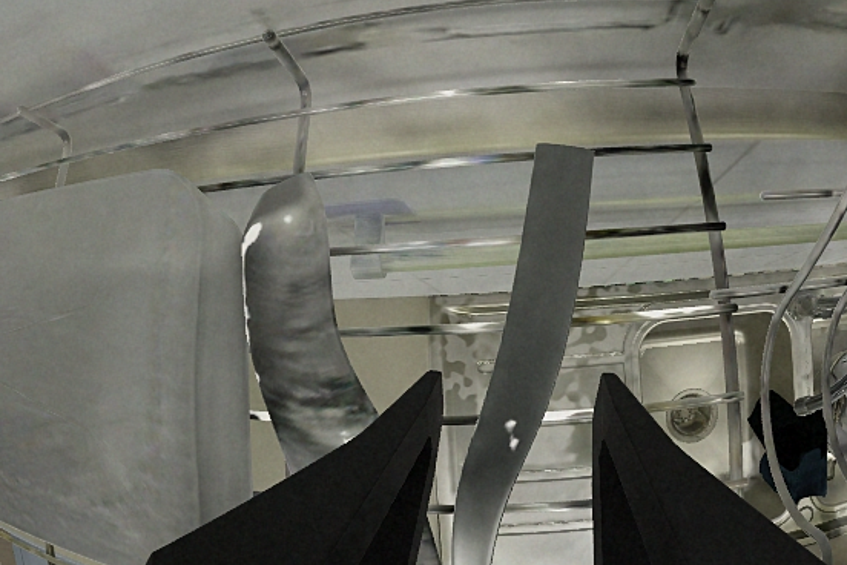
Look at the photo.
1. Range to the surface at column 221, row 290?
The surface at column 221, row 290 sits about 12.7 centimetres away.
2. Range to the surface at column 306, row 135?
The surface at column 306, row 135 sits about 17.1 centimetres away.
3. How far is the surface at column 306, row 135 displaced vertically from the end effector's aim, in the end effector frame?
Just 3.5 centimetres up.
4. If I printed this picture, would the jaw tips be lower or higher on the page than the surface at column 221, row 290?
In the picture, the jaw tips appear lower than the surface at column 221, row 290.
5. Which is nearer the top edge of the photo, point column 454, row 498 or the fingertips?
The fingertips are nearer the top of the photo than point column 454, row 498.
